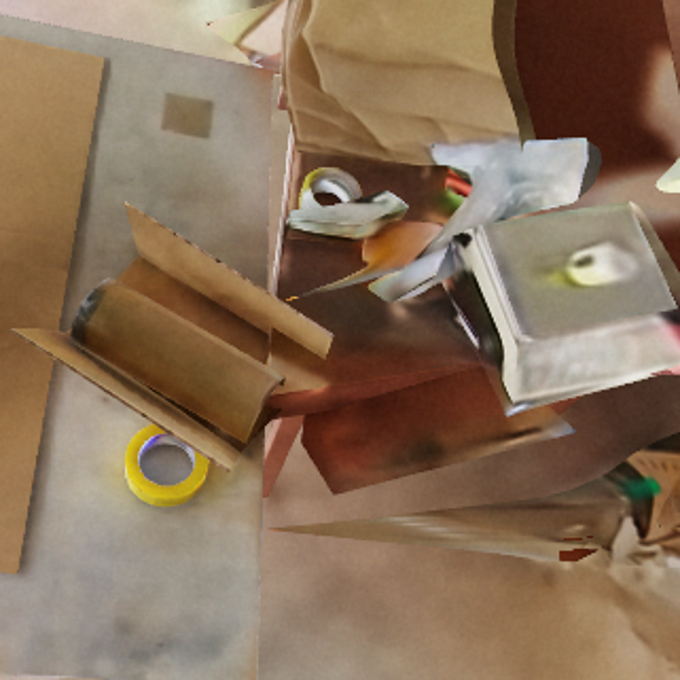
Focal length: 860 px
Q: Please give distance of the scale at pixel x=617, y=297 from the yellow tape roll at pixel x=140, y=443. No need to be exact.
A: 0.8 meters
Q: How far into the scene is the brown wrapped roll at pixel x=208, y=361, counting from the camera? No need to be exact.
A: 1.3 meters
Q: Width across the brown wrapped roll at pixel x=208, y=361, please. No need to be exact.
A: 0.1 meters
Q: I want to know how far the yellow tape roll at pixel x=140, y=443 is from the camera. No need to be exact.
A: 1.3 meters
